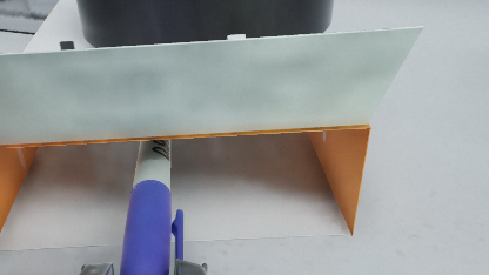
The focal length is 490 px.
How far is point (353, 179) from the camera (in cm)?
16.1
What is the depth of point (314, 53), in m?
0.114
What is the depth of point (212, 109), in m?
0.134
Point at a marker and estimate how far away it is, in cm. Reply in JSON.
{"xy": [148, 167], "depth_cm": 15.4}
